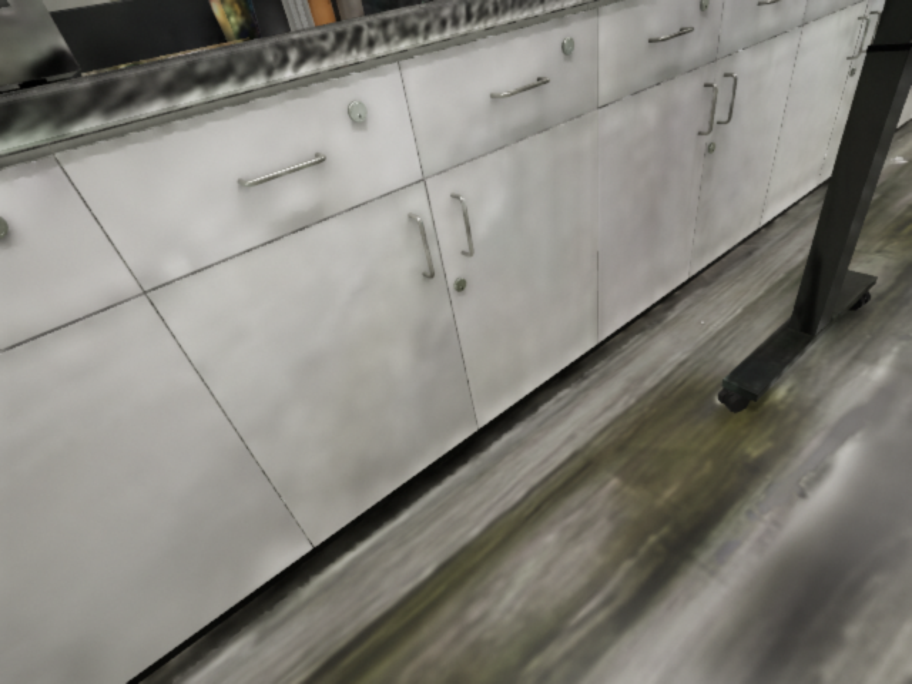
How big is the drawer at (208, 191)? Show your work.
Physical size ≈ 39.7 cm
Opposite edges: (98, 222), (414, 136)
Size in pixels = √((414 − 98)² + (222 − 136)²) = 327 px
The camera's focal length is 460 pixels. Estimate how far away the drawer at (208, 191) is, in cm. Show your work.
Depth = focal length × physical size / size in pixels = 460 × 39.7 / 327 = 55.8 cm
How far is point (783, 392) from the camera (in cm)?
109.6
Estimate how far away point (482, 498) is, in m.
1.011
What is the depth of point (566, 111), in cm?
82.1
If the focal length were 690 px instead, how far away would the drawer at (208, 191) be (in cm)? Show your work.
Depth = focal length × physical size / size in pixels = 690 × 39.7 / 327 = 83.8 cm
